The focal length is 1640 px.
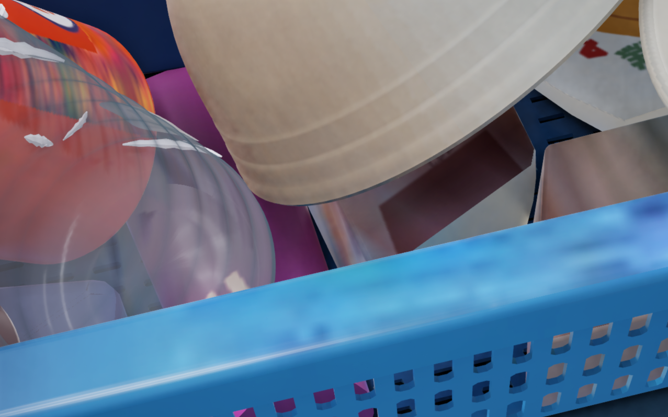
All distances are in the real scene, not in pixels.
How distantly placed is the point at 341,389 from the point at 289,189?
0.041 meters

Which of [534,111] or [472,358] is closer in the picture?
[472,358]

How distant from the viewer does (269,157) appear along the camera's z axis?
32.7 cm

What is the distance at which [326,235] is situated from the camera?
1.314 feet

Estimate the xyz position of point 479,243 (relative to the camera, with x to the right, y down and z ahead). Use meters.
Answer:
(0.024, 0.006, 0.273)

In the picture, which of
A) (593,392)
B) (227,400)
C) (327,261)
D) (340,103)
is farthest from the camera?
(327,261)

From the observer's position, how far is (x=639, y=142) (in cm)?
37.4

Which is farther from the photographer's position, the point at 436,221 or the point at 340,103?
the point at 436,221

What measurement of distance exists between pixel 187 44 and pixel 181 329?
81 mm

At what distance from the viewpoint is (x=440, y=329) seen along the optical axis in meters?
0.266

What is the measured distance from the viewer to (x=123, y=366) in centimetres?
26.5

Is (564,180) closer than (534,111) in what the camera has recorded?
Yes

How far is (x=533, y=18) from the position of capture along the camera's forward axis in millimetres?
296

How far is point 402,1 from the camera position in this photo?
0.296 metres

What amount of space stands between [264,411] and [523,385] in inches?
2.30

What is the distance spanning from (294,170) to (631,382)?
3.60 inches

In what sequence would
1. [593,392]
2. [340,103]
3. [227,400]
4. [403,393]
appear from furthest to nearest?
1. [593,392]
2. [403,393]
3. [340,103]
4. [227,400]

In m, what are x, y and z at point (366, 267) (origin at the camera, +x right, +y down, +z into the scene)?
(0.005, 0.010, 0.273)

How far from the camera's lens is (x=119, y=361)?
0.871 feet

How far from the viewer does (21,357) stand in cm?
26.8

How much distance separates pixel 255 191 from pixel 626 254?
3.97 inches

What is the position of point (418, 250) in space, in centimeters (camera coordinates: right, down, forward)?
(1.4, 0.7, 27.4)

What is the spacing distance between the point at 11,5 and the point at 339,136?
0.316 ft
